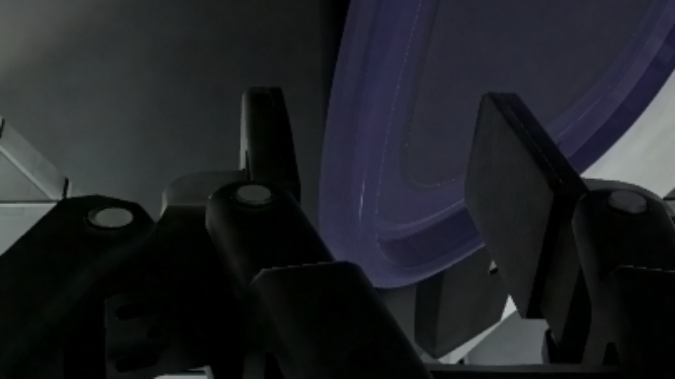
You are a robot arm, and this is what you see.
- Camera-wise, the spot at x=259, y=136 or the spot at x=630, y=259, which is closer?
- The spot at x=630, y=259
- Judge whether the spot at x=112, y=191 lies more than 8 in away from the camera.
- Yes
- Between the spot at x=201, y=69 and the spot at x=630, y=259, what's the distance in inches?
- 7.5 in
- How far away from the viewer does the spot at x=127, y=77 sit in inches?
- 13.4 in
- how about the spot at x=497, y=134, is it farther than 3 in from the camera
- Yes
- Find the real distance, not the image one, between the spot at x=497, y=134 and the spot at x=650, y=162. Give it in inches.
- 10.7 in
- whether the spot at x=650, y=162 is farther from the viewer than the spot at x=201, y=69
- Yes
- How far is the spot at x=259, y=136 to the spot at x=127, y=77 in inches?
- 8.0 in
